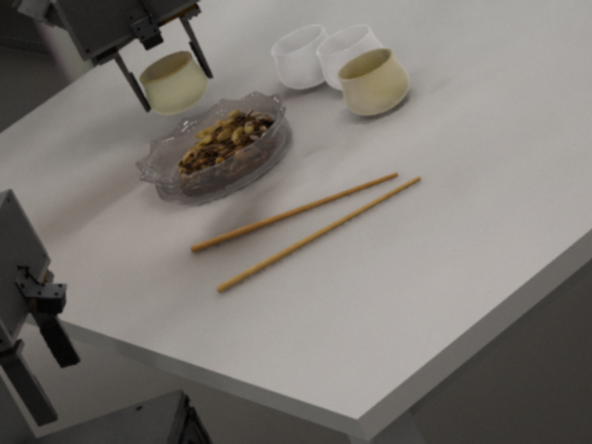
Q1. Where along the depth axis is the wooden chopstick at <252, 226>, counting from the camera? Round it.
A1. 3.1 m

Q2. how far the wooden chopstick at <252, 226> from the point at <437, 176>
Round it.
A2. 0.2 m

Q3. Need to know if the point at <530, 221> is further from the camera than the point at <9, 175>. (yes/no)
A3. No

